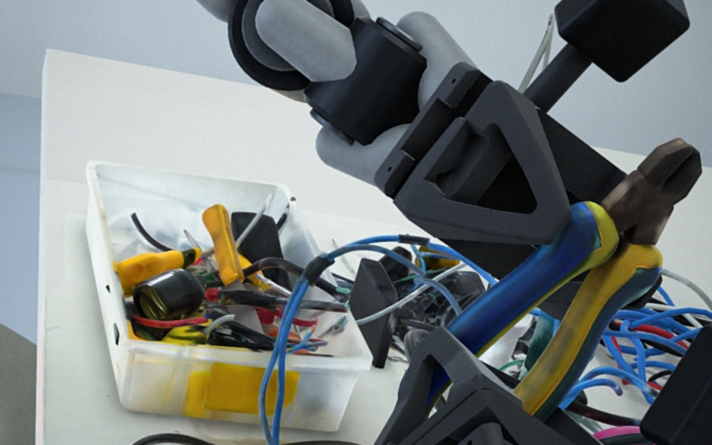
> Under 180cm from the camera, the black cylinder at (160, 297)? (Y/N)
Y
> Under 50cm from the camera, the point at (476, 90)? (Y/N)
N
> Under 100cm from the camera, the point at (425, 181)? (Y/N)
Y
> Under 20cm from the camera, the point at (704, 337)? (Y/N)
N
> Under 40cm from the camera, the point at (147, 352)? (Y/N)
N
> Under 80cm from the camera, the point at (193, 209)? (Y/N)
N
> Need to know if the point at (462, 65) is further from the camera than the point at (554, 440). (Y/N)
Y
